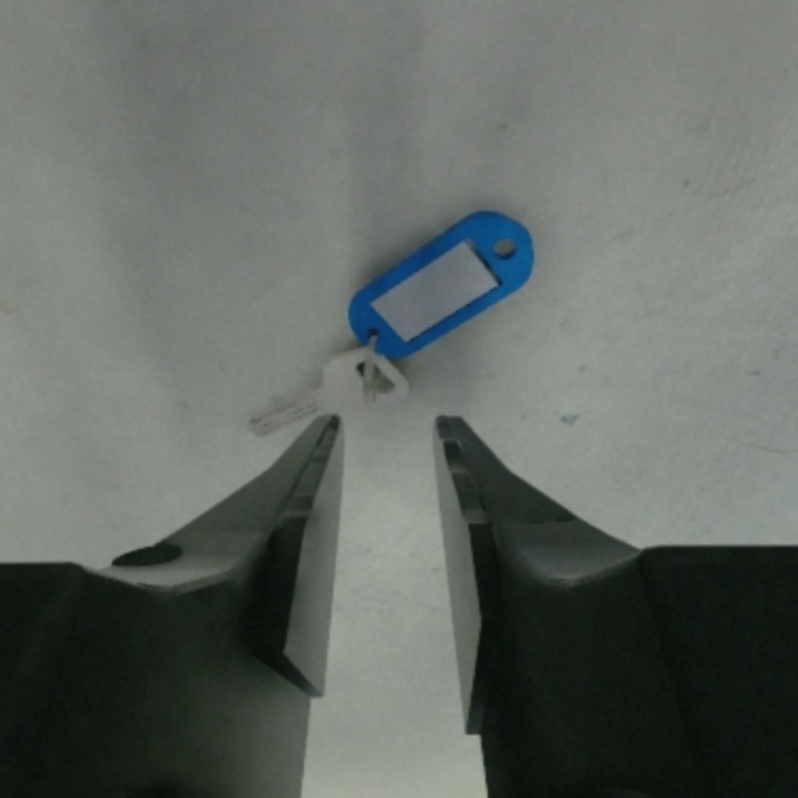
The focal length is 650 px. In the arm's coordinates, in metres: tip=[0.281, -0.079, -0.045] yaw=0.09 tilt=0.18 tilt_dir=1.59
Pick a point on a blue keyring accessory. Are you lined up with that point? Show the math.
Blue keyring accessory: pixel (431, 309)
Going straight down, the gripper lands at: (387, 333)
Gap right in the image ≈ 0.011 m
Gap up in the image ≈ 0.006 m
Image right, in the arm's axes = (cos(yaw), sin(yaw)) = (cos(0.09), sin(0.09)) = (0.996, 0.090)
Image up, in the arm's axes = (-sin(yaw), cos(yaw)) = (-0.090, 0.996)
Move = gap right · image right + gap up · image up = 0.011 · (0.996, 0.090) + 0.006 · (-0.090, 0.996) = (0.010, 0.007) m
Goal = tip + move = (0.281, -0.079) + (0.010, 0.007) = (0.291, -0.072) m
Length of the move = √(0.010² + 0.007²) = 0.012 m
Lined up (within 0.02 m)? 0.012 < 0.02, so yes
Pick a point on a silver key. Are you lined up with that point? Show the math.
Silver key: pixel (338, 372)
Going straight down, the gripper lands at: (387, 333)
Gap right in the image ≈ -0.014 m
Gap up in the image ≈ -0.014 m
Image right, in the arm's axes = (cos(yaw), sin(yaw)) = (cos(0.09), sin(0.09)) = (0.996, 0.090)
Image up, in the arm's axes = (-sin(yaw), cos(yaw)) = (-0.090, 0.996)
Move = gap right · image right + gap up · image up = -0.014 · (0.996, 0.090) + (-0.014) · (-0.090, 0.996) = (-0.013, -0.015) m
Goal = tip + move = (0.281, -0.079) + (-0.013, -0.015) = (0.268, -0.094) m
Length of the move = √((-0.013)² + (-0.015)²) = 0.01985 m
Lined up (within 0.02 m)? 0.01985 < 0.02, so yes
